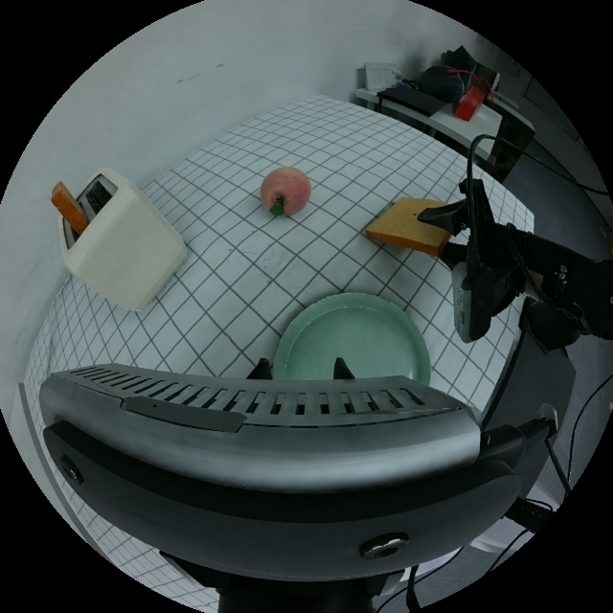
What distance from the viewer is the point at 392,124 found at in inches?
17.37

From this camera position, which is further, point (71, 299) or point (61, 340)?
point (71, 299)

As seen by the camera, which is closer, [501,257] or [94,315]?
[501,257]

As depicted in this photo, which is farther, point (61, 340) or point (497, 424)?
point (61, 340)

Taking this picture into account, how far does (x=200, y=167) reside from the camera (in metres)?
0.40

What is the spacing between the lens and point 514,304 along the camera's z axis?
266 millimetres

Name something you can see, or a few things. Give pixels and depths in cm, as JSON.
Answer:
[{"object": "pink peach", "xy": [276, 196], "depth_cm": 28.7}, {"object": "rucksack", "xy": [425, 87], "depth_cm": 63.5}, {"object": "red box", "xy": [465, 111], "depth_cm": 55.0}, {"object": "white box", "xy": [374, 72], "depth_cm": 53.5}]

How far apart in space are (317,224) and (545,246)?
293mm

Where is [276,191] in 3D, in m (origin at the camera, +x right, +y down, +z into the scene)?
(-0.041, -0.157, 0.273)

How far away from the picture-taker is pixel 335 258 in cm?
29.7

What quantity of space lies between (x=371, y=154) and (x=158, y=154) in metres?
0.51

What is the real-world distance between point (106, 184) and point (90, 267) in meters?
0.13

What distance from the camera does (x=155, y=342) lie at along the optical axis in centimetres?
27.1

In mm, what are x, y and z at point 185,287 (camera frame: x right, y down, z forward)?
(-180, -28, 297)

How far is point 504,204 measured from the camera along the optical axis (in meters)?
0.34

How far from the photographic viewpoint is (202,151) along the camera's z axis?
42.3 centimetres

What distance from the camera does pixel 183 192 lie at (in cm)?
37.1

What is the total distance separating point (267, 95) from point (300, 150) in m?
0.34
